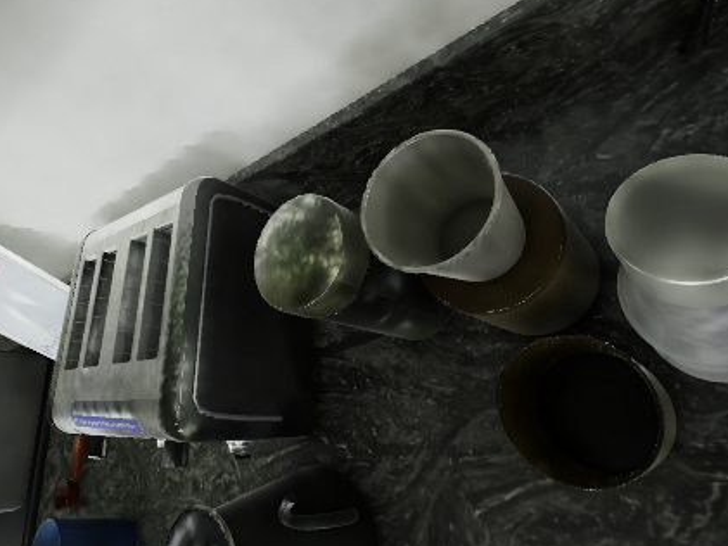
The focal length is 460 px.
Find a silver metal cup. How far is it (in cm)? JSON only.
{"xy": [481, 235], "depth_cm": 24.0}
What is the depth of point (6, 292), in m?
0.733
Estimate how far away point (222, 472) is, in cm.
59.0
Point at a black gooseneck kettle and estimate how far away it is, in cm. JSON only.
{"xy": [312, 512], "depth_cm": 40.9}
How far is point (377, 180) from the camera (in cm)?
30.1
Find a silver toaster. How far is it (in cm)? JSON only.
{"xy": [163, 334], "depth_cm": 42.8}
